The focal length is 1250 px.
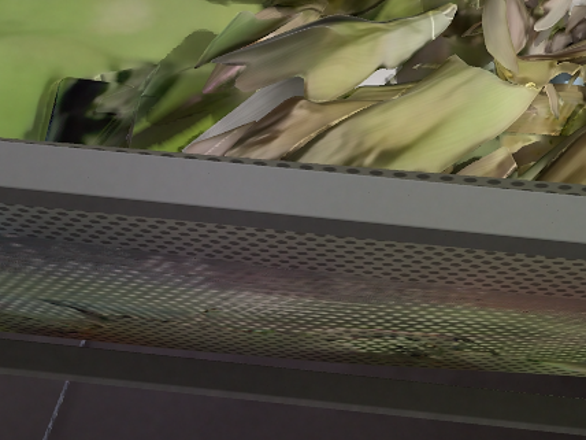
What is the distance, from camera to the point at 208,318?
0.900m

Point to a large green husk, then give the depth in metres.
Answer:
[438,124], 0.956 metres

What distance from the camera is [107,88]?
3.442ft

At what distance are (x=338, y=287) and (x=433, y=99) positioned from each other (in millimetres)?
230

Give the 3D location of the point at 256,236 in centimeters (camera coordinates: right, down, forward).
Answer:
(-2.1, 0.9, 71.3)

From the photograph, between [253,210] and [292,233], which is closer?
[253,210]

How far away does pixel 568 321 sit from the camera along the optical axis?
2.727 feet

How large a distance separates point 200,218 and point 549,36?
1.818 feet

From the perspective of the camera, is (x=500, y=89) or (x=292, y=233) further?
(x=500, y=89)

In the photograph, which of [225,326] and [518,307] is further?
[225,326]

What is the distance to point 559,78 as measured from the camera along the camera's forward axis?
3.450 ft

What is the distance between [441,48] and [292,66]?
0.504 feet

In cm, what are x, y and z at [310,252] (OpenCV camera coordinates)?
(1.0, 1.9, 73.3)

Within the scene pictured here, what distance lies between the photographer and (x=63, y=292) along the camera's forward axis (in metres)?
0.870

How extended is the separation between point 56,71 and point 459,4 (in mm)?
349

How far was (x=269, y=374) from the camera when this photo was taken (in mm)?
979

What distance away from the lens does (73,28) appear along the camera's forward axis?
1.079 metres

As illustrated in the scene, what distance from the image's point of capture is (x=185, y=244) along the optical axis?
0.740 metres
